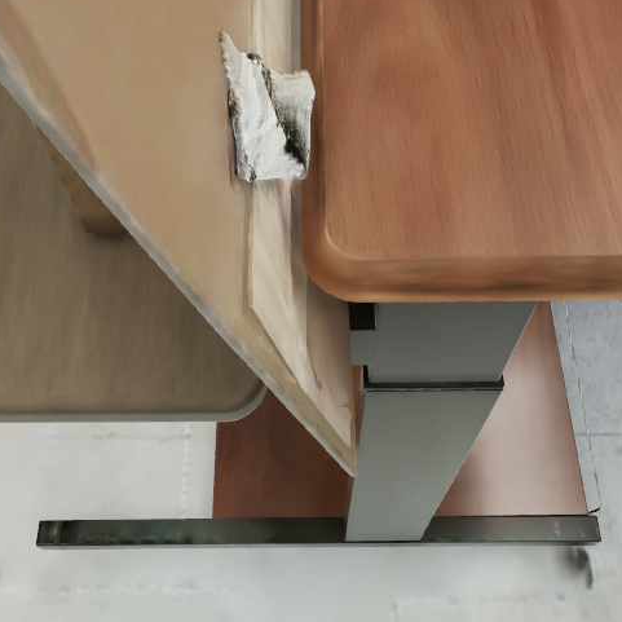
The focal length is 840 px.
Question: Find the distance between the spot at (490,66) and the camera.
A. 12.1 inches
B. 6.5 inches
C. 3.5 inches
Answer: A

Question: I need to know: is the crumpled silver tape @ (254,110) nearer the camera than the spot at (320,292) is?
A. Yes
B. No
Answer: A

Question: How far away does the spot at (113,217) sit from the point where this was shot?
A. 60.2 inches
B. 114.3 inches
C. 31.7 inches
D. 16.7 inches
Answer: D

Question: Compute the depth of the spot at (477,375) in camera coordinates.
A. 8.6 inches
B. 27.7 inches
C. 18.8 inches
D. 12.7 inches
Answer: C

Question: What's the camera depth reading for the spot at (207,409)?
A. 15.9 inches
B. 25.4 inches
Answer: A

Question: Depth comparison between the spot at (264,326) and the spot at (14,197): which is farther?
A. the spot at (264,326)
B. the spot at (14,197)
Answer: B

